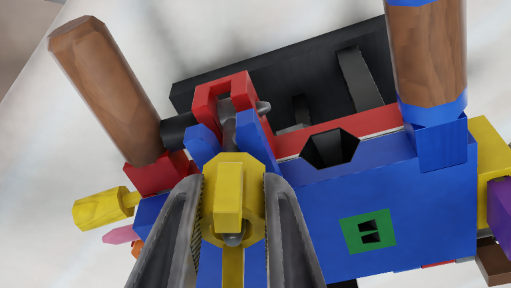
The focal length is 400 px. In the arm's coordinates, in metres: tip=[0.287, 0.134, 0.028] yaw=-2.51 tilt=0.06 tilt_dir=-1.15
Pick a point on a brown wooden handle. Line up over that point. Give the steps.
Brown wooden handle: pixel (85, 50)
Where the gripper would land: (236, 120)
Gap right in the picture: about -0.047 m
Gap up in the picture: about 0.027 m
Picture right, in the arm's axes = (cos(yaw), sin(yaw)) = (cos(-2.51), sin(-2.51)) = (-0.807, -0.590)
Picture up, in the arm's axes = (-sin(yaw), cos(yaw)) = (0.590, -0.807)
Move = gap right * picture right + gap up * picture up = -0.047 * (-0.807, -0.590) + 0.027 * (0.590, -0.807) = (0.054, 0.006) m
New position = tip + move = (0.287, 0.134) + (0.054, 0.006) = (0.341, 0.140) m
Distance to move = sqrt(0.054^2 + 0.006^2) = 0.054 m
Lined up before moving (within 0.02 m)? 0.054 >= 0.02, so no
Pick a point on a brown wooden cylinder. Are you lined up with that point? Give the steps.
Brown wooden cylinder: pixel (438, 67)
Where the gripper would land: (236, 120)
Gap right in the picture: about 0.057 m
Gap up in the picture: about 0.032 m
Picture right, in the arm's axes = (cos(yaw), sin(yaw)) = (cos(-2.51), sin(-2.51)) = (-0.807, -0.590)
Picture up, in the arm's axes = (-sin(yaw), cos(yaw)) = (0.590, -0.807)
Move = gap right * picture right + gap up * picture up = 0.057 * (-0.807, -0.590) + 0.032 * (0.590, -0.807) = (-0.027, -0.059) m
New position = tip + move = (0.287, 0.134) + (-0.027, -0.059) = (0.260, 0.075) m
Distance to move = sqrt((-0.027)^2 + (-0.059)^2) = 0.065 m
Lined up (within 0.02 m)? 0.065 >= 0.02, so no
